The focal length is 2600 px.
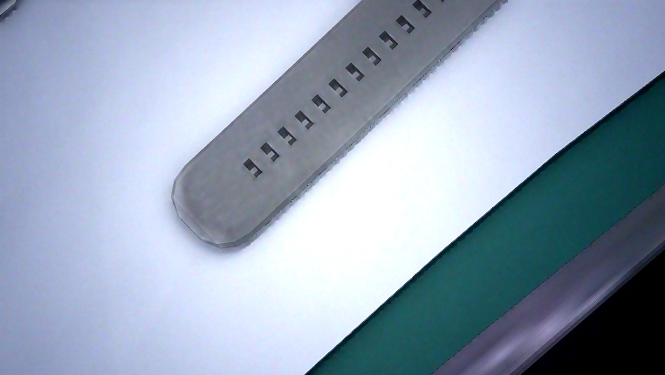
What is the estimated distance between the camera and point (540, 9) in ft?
1.938

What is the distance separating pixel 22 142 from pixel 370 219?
0.080 m

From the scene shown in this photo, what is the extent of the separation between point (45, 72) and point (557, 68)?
0.116 meters

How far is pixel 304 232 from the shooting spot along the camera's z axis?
580mm

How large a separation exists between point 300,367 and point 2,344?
2.60 inches

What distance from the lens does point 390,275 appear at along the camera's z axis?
0.578m

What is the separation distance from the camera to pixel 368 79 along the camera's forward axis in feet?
1.913

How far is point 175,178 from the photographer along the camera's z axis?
57.9cm

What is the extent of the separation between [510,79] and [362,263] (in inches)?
2.12

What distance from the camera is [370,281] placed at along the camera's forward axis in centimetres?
57.8

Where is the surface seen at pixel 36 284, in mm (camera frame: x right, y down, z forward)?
(-66, 21, 576)

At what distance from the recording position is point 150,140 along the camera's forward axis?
0.583 metres

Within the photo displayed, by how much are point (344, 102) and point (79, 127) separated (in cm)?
6.0

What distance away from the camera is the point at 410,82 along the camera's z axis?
583 millimetres

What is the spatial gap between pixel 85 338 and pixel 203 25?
0.249 ft

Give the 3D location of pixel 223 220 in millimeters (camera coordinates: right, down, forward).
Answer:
(-24, 7, 576)

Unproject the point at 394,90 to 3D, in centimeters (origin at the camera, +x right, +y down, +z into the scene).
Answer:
(1.4, -2.2, 58.2)

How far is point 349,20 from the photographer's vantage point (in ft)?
1.923
